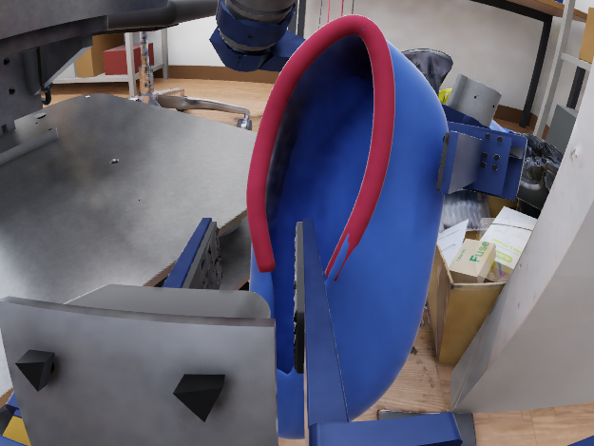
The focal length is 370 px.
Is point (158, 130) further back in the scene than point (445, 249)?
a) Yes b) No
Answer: b)
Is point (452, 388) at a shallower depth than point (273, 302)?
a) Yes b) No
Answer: b)
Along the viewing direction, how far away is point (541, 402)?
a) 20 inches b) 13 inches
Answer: a)
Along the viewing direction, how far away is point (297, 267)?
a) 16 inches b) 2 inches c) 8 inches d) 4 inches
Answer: d)
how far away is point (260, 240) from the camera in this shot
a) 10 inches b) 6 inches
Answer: b)
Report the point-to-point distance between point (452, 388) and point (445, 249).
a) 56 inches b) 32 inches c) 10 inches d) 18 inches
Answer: c)
